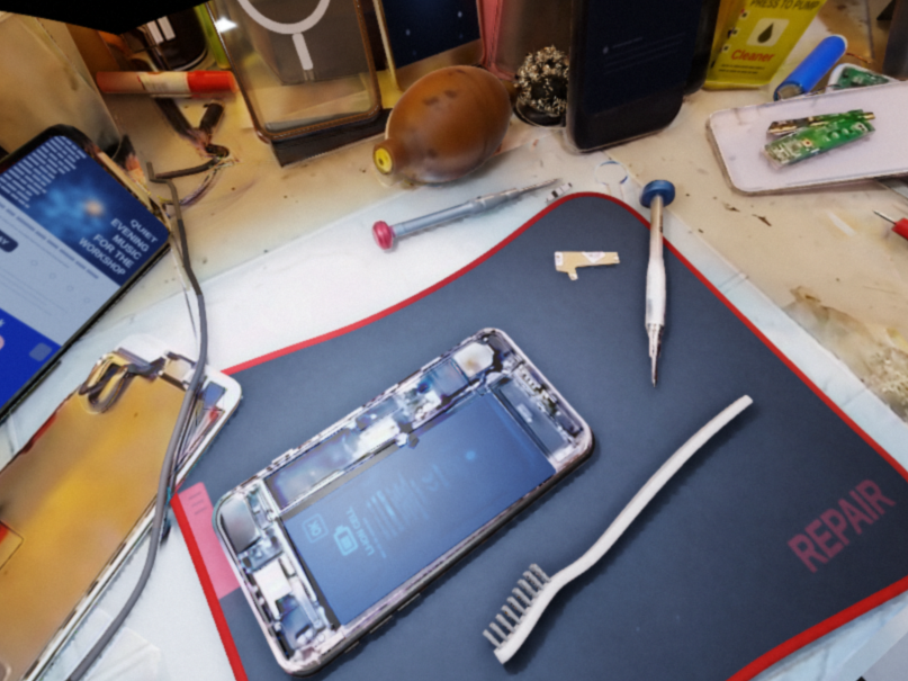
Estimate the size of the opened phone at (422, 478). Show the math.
Actual size ≈ 15.7 cm
Edge pixels: (248, 600), (553, 387)
Size in the image = √((553 - 248)² + (600 - 387)²) = 372 px
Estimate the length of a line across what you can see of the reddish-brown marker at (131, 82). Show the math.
Actual size ≈ 6.4 cm
Edge pixels: (97, 82), (193, 82)
Size in the image = 193 - 97 = 96 px
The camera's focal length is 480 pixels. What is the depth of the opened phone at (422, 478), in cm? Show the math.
Distance = focal length · actual size / size in the image = 480 · 15.7 / 372 = 20.3 cm
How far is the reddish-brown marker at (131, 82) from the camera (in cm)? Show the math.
Distance = focal length · actual size / size in the image = 480 · 6.4 / 96 = 32.0 cm
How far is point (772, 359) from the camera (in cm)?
23.5
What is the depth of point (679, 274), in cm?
25.8
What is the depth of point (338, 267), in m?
0.263
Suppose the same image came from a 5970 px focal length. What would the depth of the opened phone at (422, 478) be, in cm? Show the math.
Distance = focal length · actual size / size in the image = 5970 · 15.7 / 372 = 252.0 cm
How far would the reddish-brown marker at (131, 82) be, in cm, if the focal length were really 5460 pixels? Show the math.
Distance = focal length · actual size / size in the image = 5460 · 6.4 / 96 = 364.0 cm
